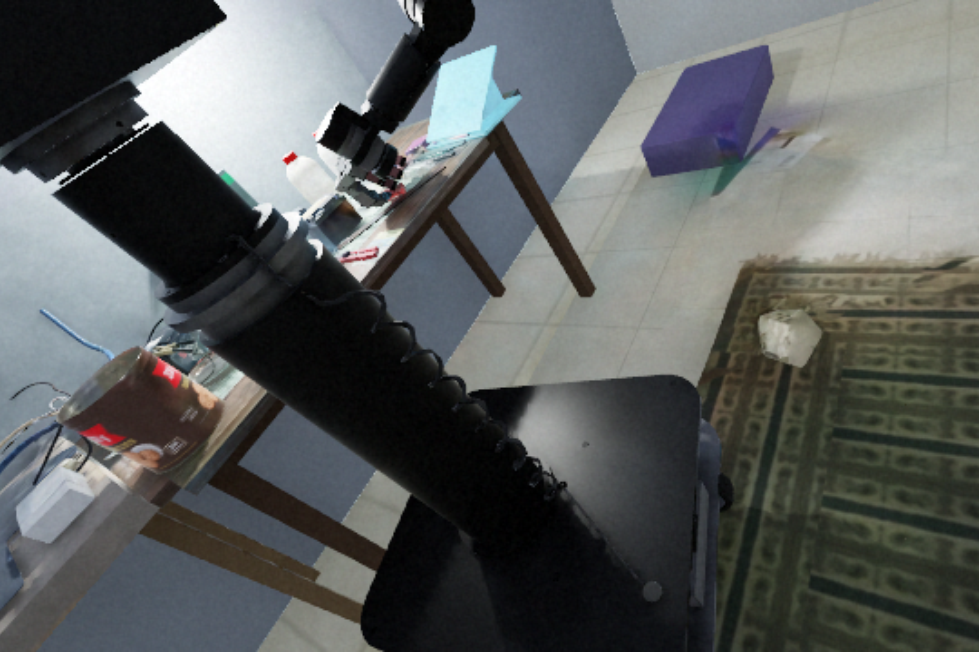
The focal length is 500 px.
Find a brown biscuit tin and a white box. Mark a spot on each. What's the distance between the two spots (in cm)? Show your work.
Brown biscuit tin: at (165, 421), depth ≈ 81.9 cm
White box: at (35, 517), depth ≈ 79.4 cm
Offset in the image plane ≈ 23.9 cm
Depth offset = 81.9 − 79.4 = 2.5 cm
Total distance = √(offset in the image plane² + depth offset²) = √(23.9² + 2.5²) = 24.0 cm
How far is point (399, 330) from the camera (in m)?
0.66
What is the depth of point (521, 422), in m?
1.04
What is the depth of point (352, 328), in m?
0.58
